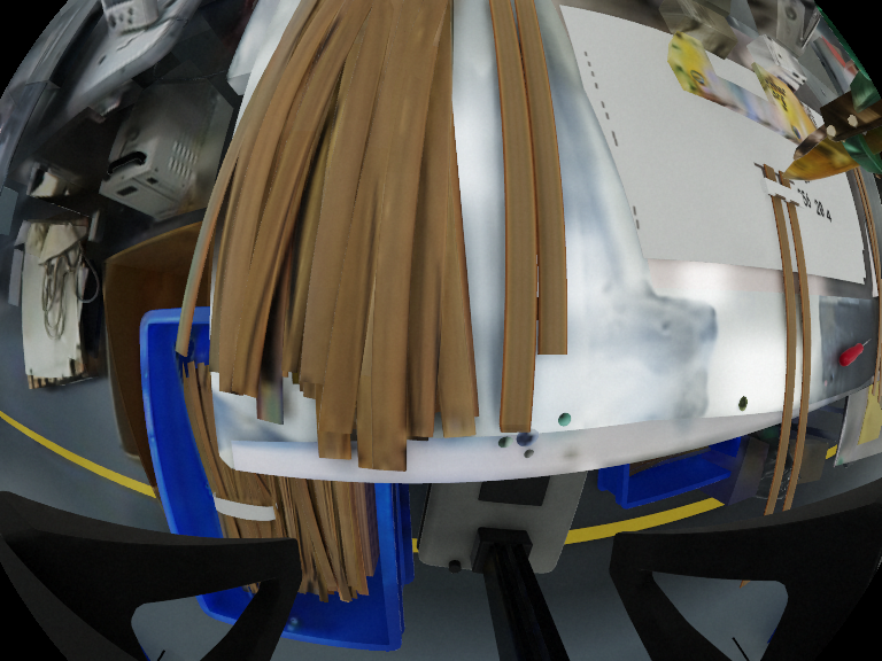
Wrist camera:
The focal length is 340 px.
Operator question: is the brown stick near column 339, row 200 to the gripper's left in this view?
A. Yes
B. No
A.
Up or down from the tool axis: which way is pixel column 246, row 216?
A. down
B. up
B.
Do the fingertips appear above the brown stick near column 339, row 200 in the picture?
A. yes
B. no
B.
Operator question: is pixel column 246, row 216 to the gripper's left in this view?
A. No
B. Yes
B.
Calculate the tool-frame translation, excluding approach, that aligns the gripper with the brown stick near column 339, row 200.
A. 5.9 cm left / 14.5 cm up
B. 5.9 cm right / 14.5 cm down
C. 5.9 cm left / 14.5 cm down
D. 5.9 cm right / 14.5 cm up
A.
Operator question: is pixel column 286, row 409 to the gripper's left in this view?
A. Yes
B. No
A.
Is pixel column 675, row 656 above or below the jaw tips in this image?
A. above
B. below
B.
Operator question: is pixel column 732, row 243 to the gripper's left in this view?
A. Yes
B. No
B.
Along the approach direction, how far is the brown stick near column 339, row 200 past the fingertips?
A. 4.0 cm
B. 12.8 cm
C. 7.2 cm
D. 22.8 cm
C.
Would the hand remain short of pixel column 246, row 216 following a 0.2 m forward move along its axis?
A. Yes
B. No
B.
